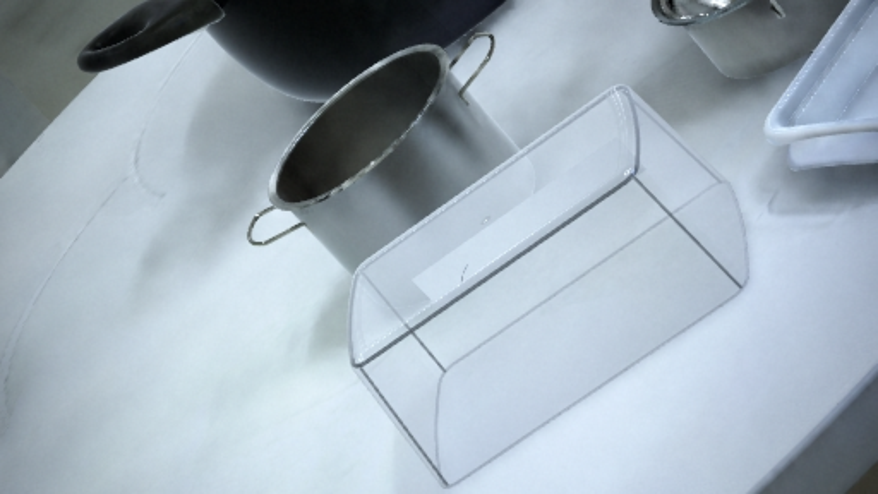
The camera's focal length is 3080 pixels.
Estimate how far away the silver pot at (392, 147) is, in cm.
128.4
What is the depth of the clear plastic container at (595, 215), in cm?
114.9
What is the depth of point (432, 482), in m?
1.163
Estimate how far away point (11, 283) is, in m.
1.665
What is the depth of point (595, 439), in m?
1.103
